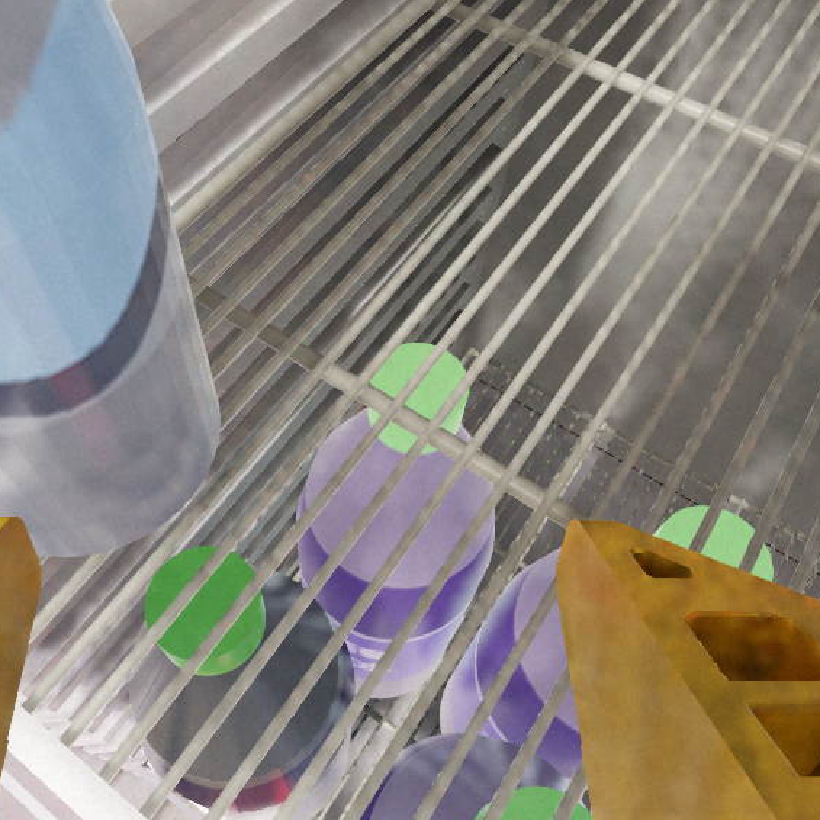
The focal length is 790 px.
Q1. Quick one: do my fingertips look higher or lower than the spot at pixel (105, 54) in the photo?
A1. The fingertips are lower in the photo.

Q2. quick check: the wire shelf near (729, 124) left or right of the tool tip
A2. I'm going with right.

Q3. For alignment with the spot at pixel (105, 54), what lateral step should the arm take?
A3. Around 2.0cm to the left.

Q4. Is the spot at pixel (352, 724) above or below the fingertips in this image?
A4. The spot at pixel (352, 724) appears below the fingertips in the image.

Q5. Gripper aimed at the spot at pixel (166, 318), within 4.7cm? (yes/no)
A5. Yes

